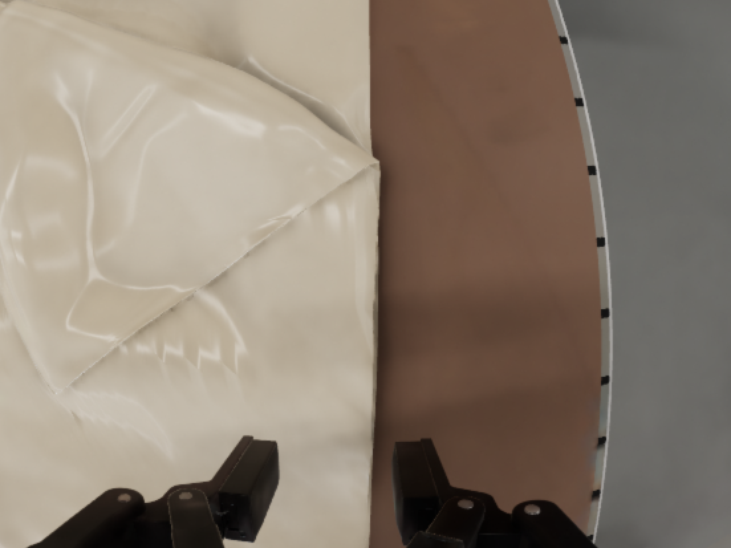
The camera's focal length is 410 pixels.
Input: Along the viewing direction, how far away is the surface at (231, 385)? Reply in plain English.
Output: The surface at (231, 385) appears at a camera distance of 7.4 inches.
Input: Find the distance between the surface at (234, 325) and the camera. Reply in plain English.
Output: The distance from the camera to the surface at (234, 325) is 7.6 inches.
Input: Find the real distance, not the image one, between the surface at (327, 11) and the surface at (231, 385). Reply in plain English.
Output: Taking depth into account, the surface at (327, 11) and the surface at (231, 385) are 7.8 inches apart.
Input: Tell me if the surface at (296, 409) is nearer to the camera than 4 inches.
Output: No
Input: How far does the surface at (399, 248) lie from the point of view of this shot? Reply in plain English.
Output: The surface at (399, 248) lies at roughly 7.8 inches from the camera.
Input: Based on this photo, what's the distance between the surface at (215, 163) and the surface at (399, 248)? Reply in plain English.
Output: The direct distance between the surface at (215, 163) and the surface at (399, 248) works out to 3.7 inches.
